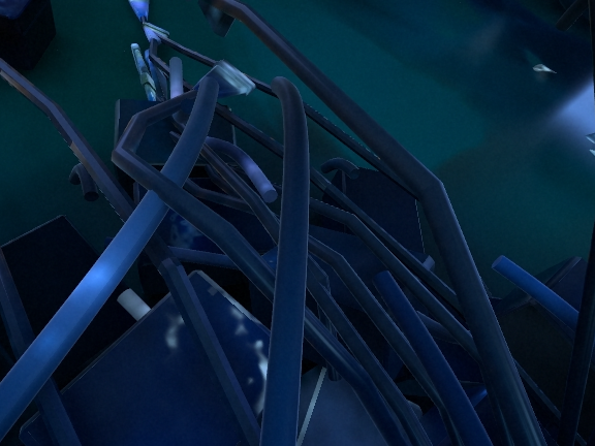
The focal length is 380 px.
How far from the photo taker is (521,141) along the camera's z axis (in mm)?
288

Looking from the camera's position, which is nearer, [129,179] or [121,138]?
[121,138]

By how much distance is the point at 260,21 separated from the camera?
0.08 meters

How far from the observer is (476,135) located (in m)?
0.28

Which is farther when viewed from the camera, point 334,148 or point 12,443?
point 334,148

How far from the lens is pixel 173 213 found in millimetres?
142

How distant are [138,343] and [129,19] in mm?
228

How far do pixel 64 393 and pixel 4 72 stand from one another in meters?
0.08

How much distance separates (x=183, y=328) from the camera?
92mm

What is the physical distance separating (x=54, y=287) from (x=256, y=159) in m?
0.12

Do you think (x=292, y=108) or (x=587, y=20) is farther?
(x=587, y=20)

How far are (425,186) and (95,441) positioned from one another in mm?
79

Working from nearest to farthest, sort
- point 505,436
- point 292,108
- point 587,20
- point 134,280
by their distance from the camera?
point 292,108, point 505,436, point 134,280, point 587,20

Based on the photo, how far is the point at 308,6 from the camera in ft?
1.00

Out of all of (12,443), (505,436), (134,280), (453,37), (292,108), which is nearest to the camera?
(292,108)

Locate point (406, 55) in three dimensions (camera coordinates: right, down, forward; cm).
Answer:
(8.6, -13.3, 30.8)

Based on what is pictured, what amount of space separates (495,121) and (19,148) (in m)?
0.30

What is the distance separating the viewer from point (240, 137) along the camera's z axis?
0.21 metres

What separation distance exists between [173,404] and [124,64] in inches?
7.89

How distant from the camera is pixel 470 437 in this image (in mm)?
64

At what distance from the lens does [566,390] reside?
100 mm

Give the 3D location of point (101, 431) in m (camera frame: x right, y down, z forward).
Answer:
(-0.040, 0.043, 0.077)

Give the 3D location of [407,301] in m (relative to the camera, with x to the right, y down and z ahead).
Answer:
(0.022, 0.016, 0.079)
